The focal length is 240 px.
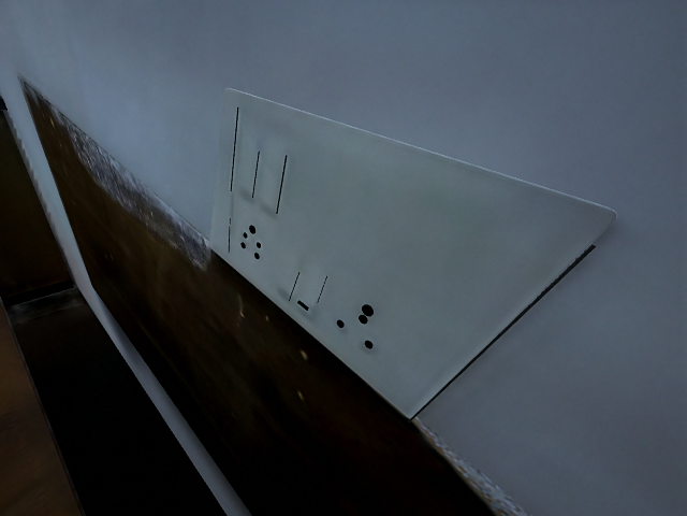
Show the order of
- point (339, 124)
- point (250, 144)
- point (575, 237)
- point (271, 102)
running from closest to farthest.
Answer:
point (575, 237)
point (339, 124)
point (271, 102)
point (250, 144)

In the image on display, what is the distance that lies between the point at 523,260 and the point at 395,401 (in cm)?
11.8

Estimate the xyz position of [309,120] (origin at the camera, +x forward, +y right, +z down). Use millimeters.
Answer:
(129, -18, -74)

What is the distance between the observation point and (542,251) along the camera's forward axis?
8.9 centimetres

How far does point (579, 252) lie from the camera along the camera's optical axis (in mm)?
84

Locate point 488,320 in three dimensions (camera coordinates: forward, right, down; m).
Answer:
(0.108, 0.065, 0.028)

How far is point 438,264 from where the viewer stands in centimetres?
11.3

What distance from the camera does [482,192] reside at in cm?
9.5

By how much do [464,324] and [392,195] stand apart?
7.1cm

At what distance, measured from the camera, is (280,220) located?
16.7 cm

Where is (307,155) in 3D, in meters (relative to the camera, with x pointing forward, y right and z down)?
(0.137, -0.021, -0.059)

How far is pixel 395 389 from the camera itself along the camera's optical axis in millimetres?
154

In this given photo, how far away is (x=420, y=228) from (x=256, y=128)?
122 millimetres

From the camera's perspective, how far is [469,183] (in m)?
0.096

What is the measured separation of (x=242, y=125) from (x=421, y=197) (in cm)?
13.0

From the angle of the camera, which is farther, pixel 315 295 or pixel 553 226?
pixel 315 295

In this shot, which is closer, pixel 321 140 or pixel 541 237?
pixel 541 237

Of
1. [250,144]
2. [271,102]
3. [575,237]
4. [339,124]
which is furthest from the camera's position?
[250,144]

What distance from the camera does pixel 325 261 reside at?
0.506 feet

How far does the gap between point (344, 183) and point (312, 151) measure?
0.027 m

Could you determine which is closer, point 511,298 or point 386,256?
point 511,298

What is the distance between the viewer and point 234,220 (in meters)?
0.199

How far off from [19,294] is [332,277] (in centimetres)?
158.5
